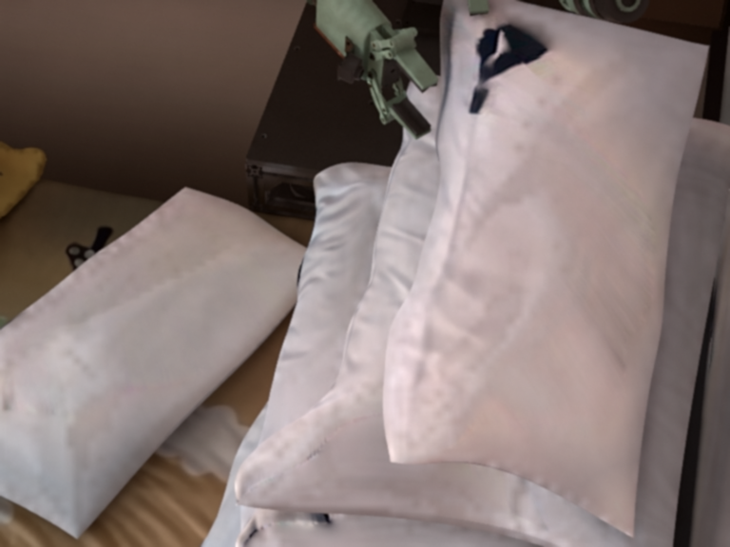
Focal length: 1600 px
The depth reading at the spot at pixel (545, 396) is 1.58 m.
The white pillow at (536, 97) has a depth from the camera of 1.78 m.
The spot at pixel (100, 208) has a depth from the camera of 2.63 m.
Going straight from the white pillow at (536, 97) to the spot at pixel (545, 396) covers 0.38 m.
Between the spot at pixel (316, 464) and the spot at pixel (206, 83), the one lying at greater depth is the spot at pixel (206, 83).
